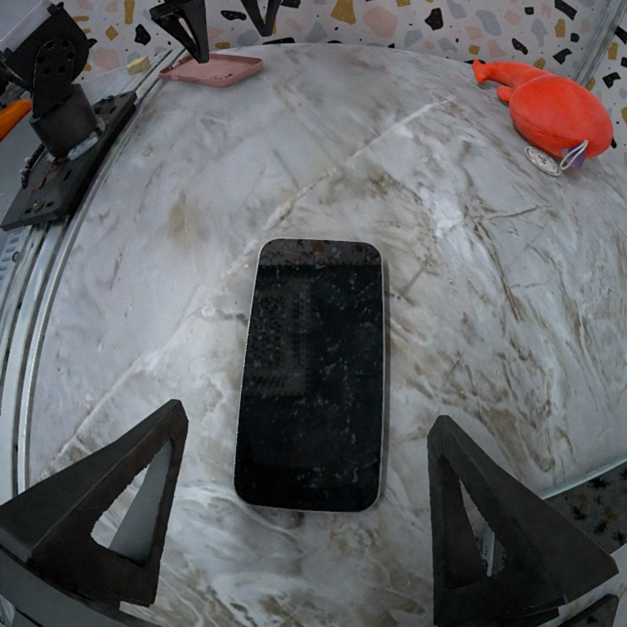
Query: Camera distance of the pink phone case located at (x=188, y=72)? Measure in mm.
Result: 293 mm
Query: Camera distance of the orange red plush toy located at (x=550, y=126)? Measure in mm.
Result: 196 mm
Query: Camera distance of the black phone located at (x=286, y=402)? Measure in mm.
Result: 143 mm
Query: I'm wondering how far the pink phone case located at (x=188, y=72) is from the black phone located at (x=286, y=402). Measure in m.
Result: 0.422 m
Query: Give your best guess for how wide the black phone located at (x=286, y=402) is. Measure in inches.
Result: 2.8 in
